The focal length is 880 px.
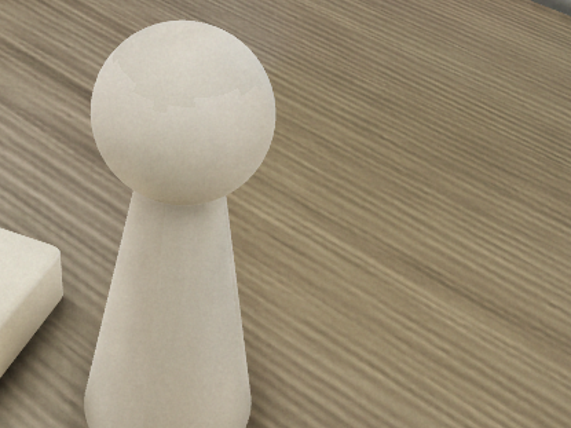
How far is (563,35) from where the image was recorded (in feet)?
0.749

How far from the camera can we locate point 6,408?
0.413 feet

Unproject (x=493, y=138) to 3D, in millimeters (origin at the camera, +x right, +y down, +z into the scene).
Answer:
(45, -16, 190)

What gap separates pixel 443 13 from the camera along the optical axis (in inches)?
9.04

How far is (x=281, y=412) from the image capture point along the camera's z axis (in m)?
0.131

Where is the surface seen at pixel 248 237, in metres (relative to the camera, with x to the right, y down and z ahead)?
(-0.007, 0.004, 0.158)

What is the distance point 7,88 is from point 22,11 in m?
0.032

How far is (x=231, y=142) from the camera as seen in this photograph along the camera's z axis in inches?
3.44

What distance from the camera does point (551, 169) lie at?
0.184 meters

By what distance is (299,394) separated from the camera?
0.439ft

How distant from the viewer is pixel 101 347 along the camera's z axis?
116mm

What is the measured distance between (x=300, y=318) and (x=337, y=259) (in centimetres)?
1.6

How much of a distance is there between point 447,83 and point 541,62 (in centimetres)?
2.9

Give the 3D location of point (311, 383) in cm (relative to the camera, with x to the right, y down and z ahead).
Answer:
(0.4, 2.6, 13.6)

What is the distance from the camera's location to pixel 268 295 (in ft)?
0.486
